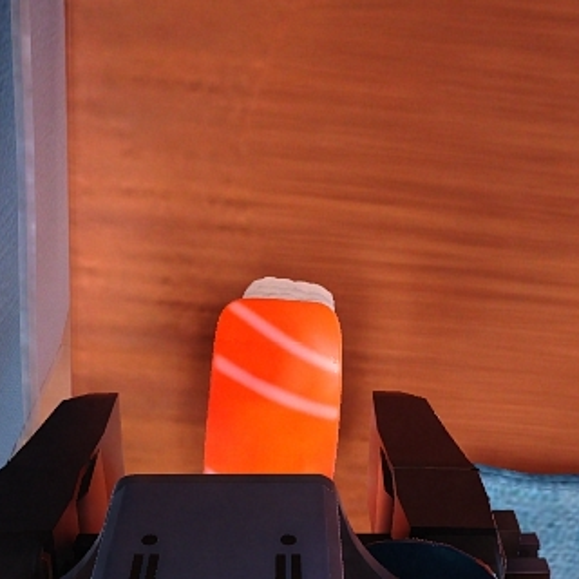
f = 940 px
end-effector offset to the salmon - right: 0.8 centimetres / up: 0.7 centimetres / forward: 0.6 centimetres
fingertip plane to pixel 335,147 - 3.5 centimetres
left/right shift for pixel 335,147 - right: 1.9 centimetres
wrist cam up-down from the gripper's centerline to pixel 335,147 - up: 5.1 centimetres
